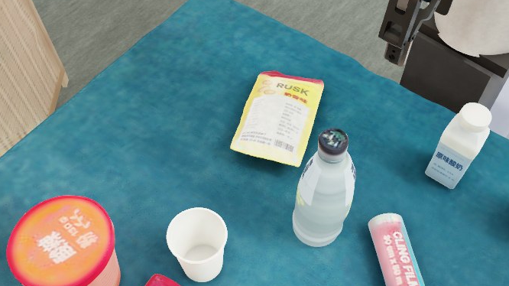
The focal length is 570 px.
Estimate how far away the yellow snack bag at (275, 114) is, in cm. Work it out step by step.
Actual span ≈ 10.4 cm
Edge pixels: (245, 106), (312, 125)
Span in the image = √((312 - 245)² + (125 - 106)²) = 70 px
Distance from the camera = focal length · actual span / span in the image = 570 · 10.4 / 70 = 84.7 cm
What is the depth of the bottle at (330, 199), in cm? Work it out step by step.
Actual span ≈ 6.4 cm
Edge pixels: (296, 193), (351, 203)
Span in the image = √((351 - 296)² + (203 - 193)²) = 56 px
Distance from the camera = focal length · actual span / span in the image = 570 · 6.4 / 56 = 65.1 cm
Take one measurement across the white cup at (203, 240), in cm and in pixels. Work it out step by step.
Actual span ≈ 6.8 cm
Edge pixels: (177, 258), (226, 226)
Span in the image = √((226 - 177)² + (258 - 226)²) = 59 px
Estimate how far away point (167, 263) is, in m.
0.738
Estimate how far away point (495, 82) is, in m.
0.964
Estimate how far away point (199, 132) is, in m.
0.853
